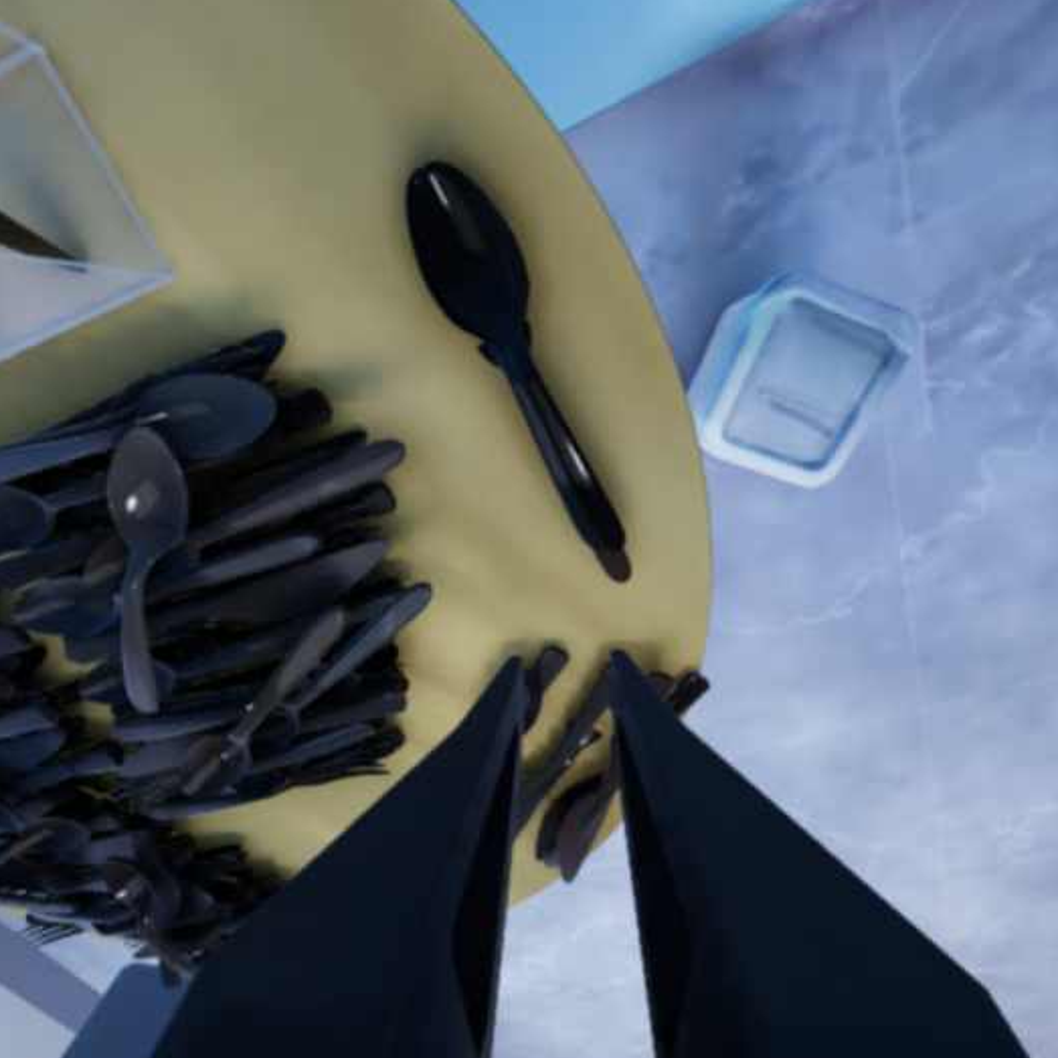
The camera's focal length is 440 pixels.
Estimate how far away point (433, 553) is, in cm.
18.7
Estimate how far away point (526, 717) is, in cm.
21.4
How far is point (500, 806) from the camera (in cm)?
9.0
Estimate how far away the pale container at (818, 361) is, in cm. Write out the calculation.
Real size ≈ 26.4 cm
Edge pixels: (711, 339), (875, 412)
Size in the image = √((875 - 711)² + (412 - 339)²) = 180 px
Depth = focal length × real size / size in the image = 440 × 26.4 / 180 = 64.5 cm
